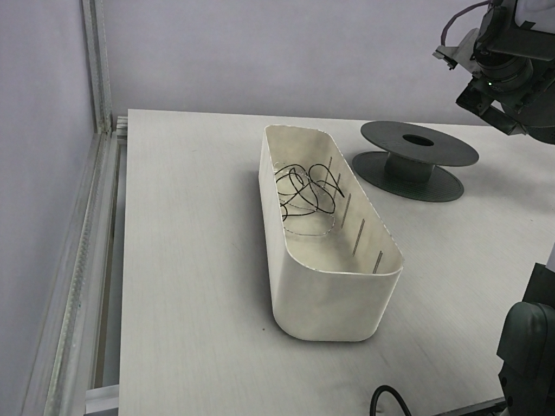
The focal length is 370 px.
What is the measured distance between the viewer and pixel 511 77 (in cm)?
49.9

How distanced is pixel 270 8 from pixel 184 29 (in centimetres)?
18.8

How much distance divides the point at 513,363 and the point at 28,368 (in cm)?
36.9

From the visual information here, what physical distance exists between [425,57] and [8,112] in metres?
0.949

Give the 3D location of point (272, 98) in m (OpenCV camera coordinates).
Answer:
(-0.011, -0.264, 0.896)

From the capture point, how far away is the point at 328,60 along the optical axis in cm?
88.8

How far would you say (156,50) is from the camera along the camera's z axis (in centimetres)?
76.6

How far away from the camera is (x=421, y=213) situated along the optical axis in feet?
1.821

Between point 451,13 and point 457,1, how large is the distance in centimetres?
2.8

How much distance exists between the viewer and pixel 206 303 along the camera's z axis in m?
0.342

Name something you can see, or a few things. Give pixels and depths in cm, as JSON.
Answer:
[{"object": "dark grey spool", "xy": [415, 167], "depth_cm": 62.6}]

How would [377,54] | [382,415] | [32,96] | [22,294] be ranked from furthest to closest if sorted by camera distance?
1. [377,54]
2. [32,96]
3. [22,294]
4. [382,415]

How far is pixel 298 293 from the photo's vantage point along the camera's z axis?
0.294m

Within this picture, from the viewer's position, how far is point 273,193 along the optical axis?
0.395m

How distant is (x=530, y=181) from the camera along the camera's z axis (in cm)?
73.9

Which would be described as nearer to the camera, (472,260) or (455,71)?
(472,260)

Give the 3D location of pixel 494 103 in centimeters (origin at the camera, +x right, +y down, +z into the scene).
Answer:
(65.2, -31.3, 111.3)

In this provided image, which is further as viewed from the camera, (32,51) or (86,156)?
(86,156)
